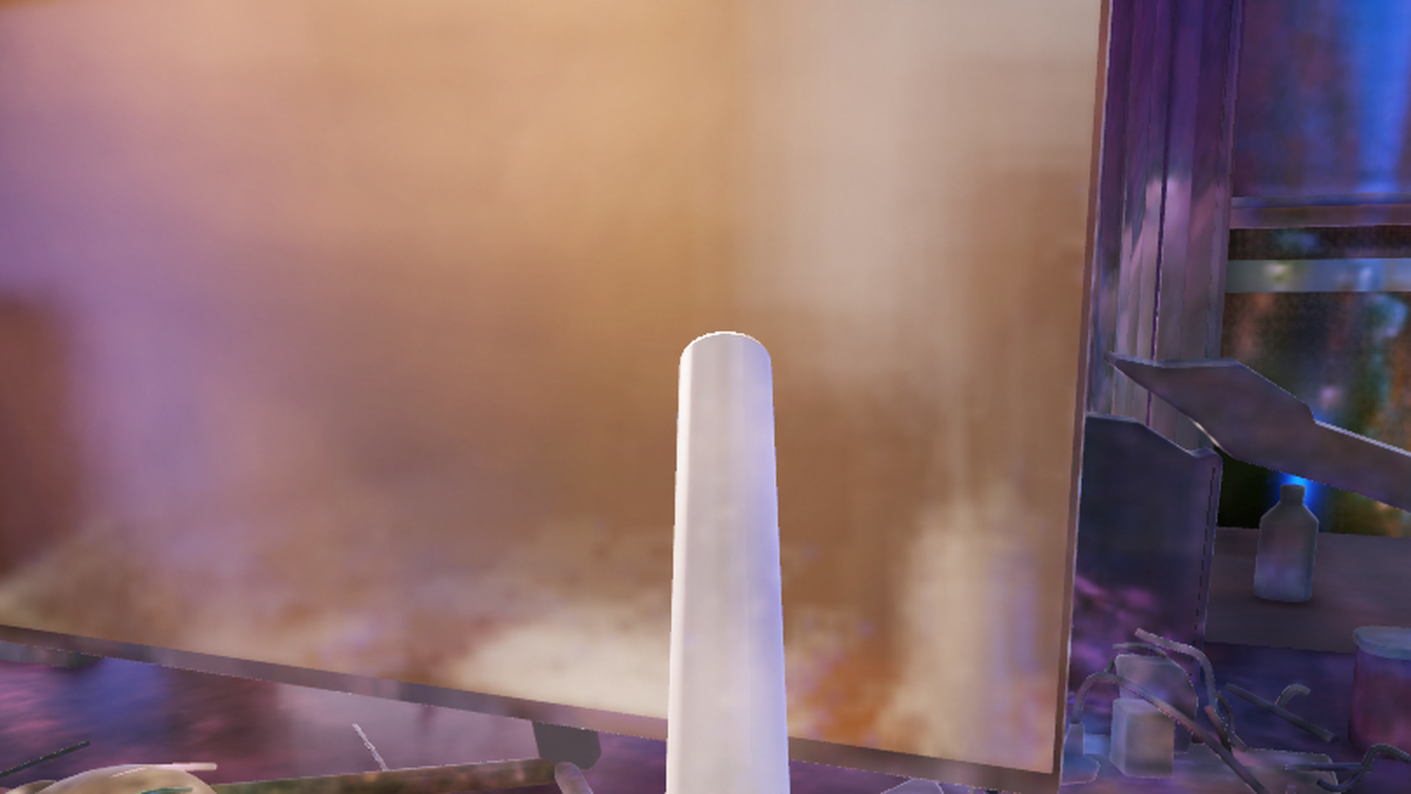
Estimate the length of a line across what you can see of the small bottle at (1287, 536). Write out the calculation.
True span ≈ 13.4 cm
Edge pixels: (1281, 601), (1293, 483)
Span in pixels = √((1293 − 1281)² + (601 − 483)²) = 119 px
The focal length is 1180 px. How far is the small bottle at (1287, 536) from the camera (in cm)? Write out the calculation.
Depth = focal length × true span ÷ span in pixels = 1180 × 13.4 ÷ 119 = 132.9 cm
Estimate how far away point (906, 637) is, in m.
0.517
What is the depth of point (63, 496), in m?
0.703
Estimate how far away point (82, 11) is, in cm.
62.3
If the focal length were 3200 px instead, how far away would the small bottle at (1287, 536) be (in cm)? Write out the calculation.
Depth = focal length × true span ÷ span in pixels = 3200 × 13.4 ÷ 119 = 360.3 cm
